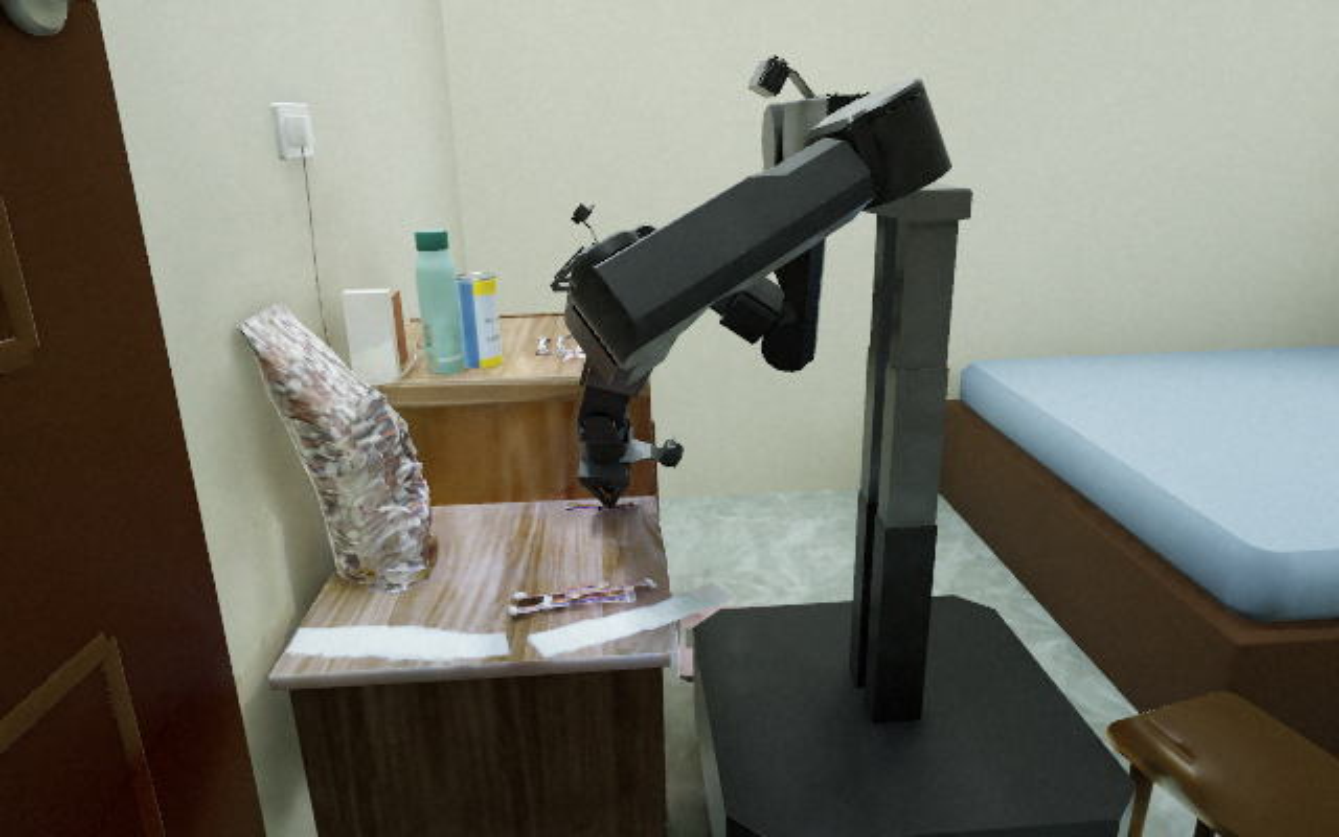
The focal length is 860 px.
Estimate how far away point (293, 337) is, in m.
1.02
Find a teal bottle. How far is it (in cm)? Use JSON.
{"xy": [444, 327], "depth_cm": 124.1}
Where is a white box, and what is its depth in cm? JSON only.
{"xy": [371, 344], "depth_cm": 122.3}
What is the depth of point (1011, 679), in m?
1.50
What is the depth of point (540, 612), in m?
1.00
